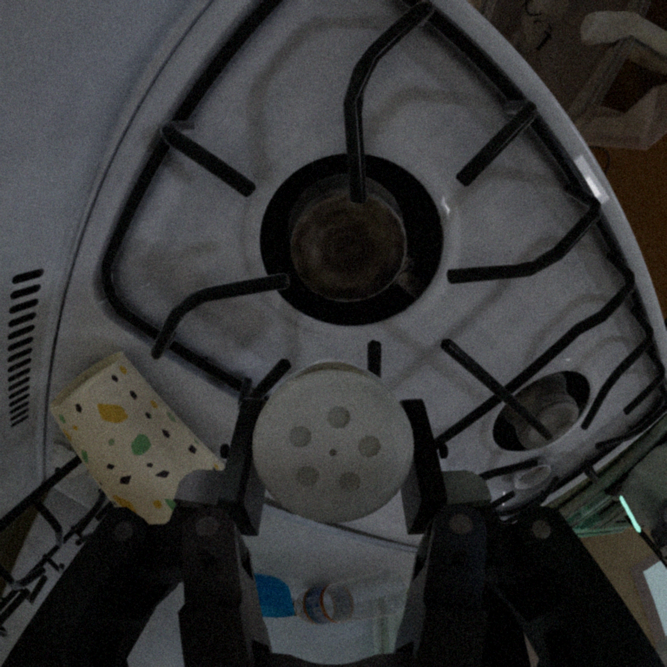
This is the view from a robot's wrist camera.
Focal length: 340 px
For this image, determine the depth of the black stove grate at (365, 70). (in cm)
9.6 cm, roughly.
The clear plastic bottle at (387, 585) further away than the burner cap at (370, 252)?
Yes
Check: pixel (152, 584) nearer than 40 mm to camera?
No
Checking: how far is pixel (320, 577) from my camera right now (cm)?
Its depth is about 39.0 cm.
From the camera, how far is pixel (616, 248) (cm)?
It's roughly 15.4 cm from the lens.
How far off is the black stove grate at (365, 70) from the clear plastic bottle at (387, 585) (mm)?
I get 480 mm.
